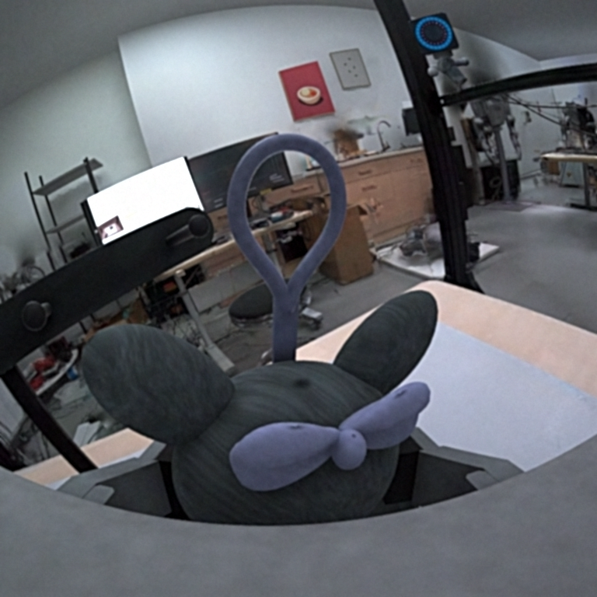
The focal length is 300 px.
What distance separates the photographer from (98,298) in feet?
0.357

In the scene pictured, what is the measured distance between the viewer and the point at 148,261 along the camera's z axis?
124 millimetres

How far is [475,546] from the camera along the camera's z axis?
2.3 cm

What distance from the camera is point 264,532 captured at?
0.107 ft

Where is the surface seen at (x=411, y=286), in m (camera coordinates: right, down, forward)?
(0.724, -0.077, 1.804)

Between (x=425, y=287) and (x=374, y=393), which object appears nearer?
(x=374, y=393)

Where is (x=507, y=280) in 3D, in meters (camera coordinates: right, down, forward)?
(1.260, -0.110, 1.473)

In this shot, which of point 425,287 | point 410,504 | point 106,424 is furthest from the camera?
point 106,424

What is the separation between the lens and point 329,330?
1.631 metres

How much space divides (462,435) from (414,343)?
0.564ft

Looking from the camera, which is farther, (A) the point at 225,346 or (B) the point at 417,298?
(A) the point at 225,346

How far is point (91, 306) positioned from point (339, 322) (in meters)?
1.616

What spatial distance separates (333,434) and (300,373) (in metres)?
0.019

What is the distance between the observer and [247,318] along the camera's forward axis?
0.985 metres

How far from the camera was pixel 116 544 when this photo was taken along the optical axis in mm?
24

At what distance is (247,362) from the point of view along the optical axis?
1.578 metres

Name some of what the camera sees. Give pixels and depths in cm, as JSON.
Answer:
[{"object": "black holder", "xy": [188, 235], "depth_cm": 10.8}]

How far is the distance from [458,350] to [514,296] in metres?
1.457
